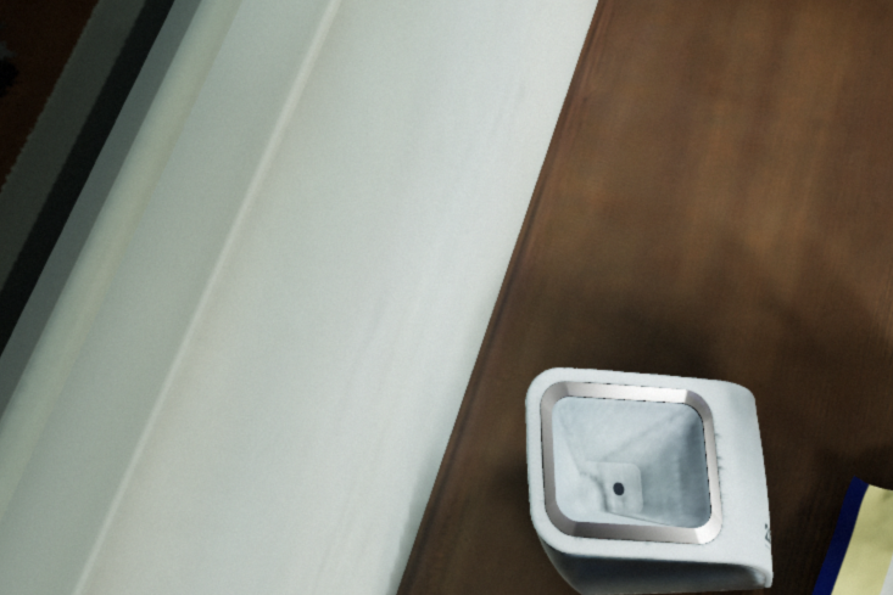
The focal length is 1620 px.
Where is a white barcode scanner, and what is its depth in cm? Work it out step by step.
Pixel: (686, 501)
Edge pixels: (643, 373), (652, 593)
Size in pixels = √((652 - 643)² + (593 - 373)²) = 220 px
True size ≈ 10.2 cm
Depth = focal length × true size / size in pixels = 1620 × 10.2 / 220 = 75.1 cm
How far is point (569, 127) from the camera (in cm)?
90.9
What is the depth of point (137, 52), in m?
0.47
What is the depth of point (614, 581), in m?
0.74
